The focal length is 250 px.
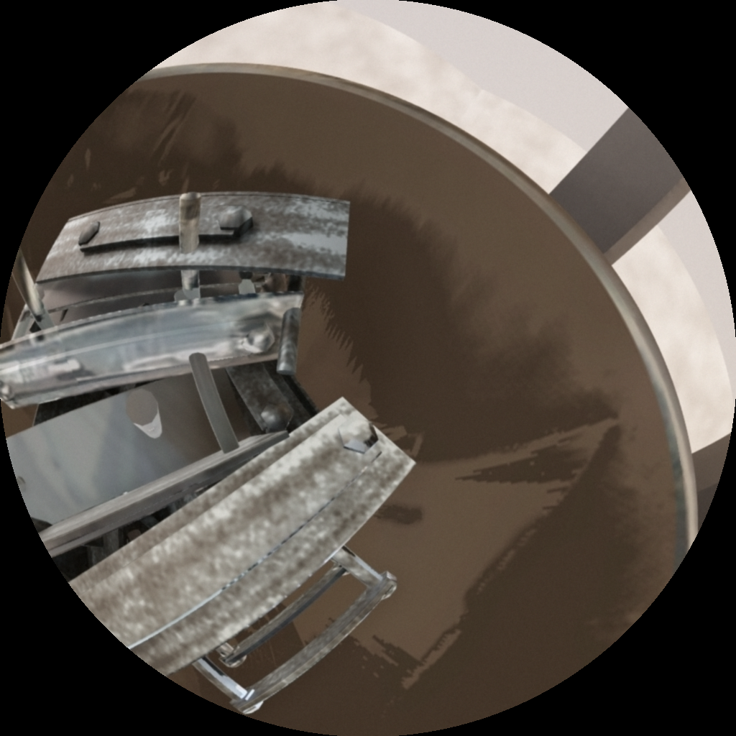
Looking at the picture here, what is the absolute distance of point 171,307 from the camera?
0.07m

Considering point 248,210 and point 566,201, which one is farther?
point 566,201

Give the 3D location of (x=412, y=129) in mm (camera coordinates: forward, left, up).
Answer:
(77, -20, 106)

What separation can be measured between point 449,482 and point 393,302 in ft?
0.30

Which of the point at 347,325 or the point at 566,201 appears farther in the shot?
the point at 566,201

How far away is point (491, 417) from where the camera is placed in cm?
8.6

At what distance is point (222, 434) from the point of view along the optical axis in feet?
0.29

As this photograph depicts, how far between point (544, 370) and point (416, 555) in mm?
90

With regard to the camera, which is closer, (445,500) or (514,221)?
(514,221)

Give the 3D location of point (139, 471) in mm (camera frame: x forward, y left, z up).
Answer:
(72, 99, -45)

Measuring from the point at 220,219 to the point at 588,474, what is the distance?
0.15 m

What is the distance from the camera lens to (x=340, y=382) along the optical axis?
189 millimetres

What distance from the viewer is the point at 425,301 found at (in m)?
0.11

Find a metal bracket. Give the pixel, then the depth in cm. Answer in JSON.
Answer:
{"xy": [131, 353], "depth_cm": 6.7}

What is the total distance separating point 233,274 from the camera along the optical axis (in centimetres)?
11.0

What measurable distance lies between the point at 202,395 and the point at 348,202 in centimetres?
10.4

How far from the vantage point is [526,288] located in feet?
0.24

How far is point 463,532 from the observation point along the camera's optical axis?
0.08 meters
